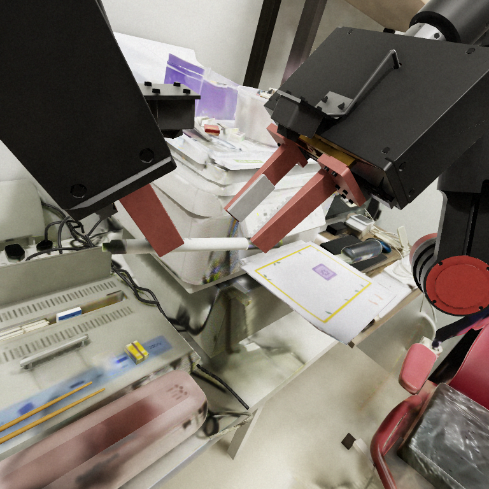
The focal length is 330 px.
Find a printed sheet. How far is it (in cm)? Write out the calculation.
Location: (312, 288)
Edges: (268, 256), (371, 320)
Apparent span = √((371 - 268)² + (320 - 256)²) = 121 px
Real span ≈ 19.6 cm
Distance from the camera = focal length × real span / apparent span = 330 × 19.6 / 121 = 53.5 cm
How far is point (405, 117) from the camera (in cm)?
19.1
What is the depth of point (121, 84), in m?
0.10
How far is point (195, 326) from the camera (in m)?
0.64
